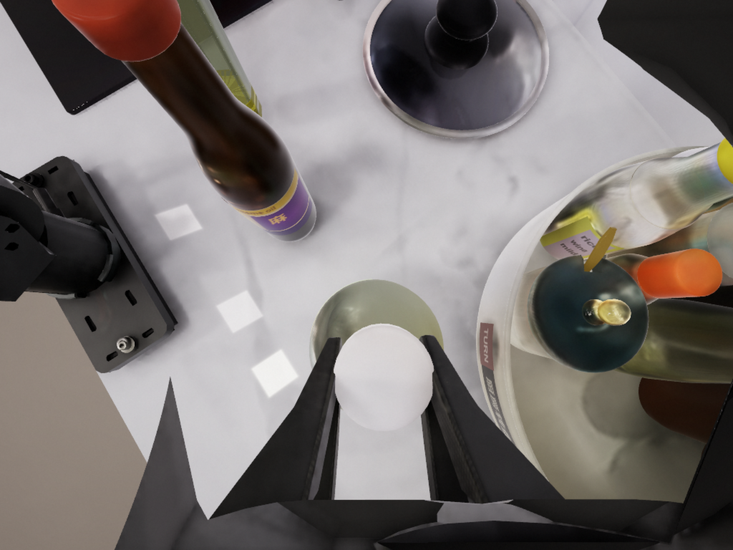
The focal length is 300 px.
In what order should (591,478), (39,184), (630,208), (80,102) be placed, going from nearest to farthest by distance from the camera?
(630,208), (591,478), (39,184), (80,102)

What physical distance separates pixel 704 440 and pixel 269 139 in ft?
1.164

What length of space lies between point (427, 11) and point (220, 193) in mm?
293

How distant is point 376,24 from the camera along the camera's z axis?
1.024ft

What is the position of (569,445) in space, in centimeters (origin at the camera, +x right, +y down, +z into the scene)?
(17.1, 14.4, 25.2)

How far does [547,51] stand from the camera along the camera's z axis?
1.009ft

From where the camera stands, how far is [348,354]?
90 mm

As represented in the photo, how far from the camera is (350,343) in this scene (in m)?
0.091

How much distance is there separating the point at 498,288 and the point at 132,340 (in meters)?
0.306

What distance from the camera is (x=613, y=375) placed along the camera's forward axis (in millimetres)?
259

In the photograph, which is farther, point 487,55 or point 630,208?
point 487,55

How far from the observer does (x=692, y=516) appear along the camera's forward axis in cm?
1.3

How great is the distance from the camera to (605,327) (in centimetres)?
18.3

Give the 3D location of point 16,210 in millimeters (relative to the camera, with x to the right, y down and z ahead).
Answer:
(-204, -38, 174)

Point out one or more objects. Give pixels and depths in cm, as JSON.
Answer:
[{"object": "dark green disc", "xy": [582, 321], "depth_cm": 18.4}, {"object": "brown sauce bottle", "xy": [254, 176], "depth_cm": 16.6}]

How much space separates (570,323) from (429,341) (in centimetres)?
13.0

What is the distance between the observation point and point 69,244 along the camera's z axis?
8.86 inches

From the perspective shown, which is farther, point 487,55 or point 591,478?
point 487,55
